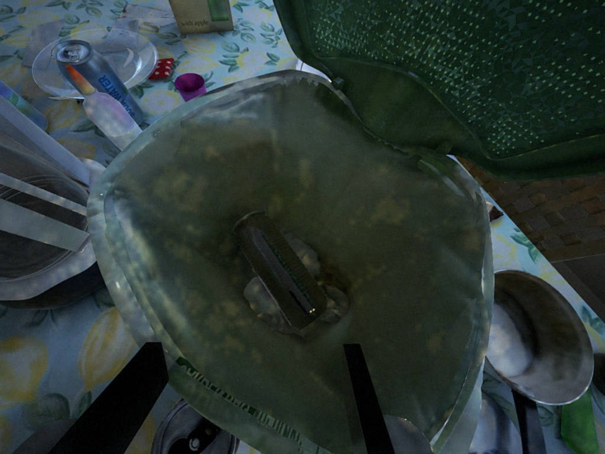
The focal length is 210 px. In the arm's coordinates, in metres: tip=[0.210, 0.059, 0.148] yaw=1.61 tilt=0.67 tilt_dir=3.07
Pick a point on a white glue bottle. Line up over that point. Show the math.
White glue bottle: at (107, 108)
Spot straight below the gripper: (273, 323)
Offset right in the image ≈ -0.255 m
Offset up in the image ≈ 0.294 m
Image right, in the arm's axes = (cos(yaw), sin(yaw)) = (cos(1.61), sin(1.61)) = (-0.039, 0.999)
Image up, in the arm's axes = (-sin(yaw), cos(yaw)) = (-0.999, -0.039)
Move = offset right · image right + offset up · image up = -0.255 · (-0.039, 0.999) + 0.294 · (-0.999, -0.039) = (-0.284, -0.266) m
Target = tip + move = (0.210, 0.059) + (-0.284, -0.266) = (-0.074, -0.207) m
Length of the move = √((-0.284)² + (-0.266)²) = 0.389 m
Lined up to begin with (within 0.02 m)? 0.389 ≥ 0.02, so no
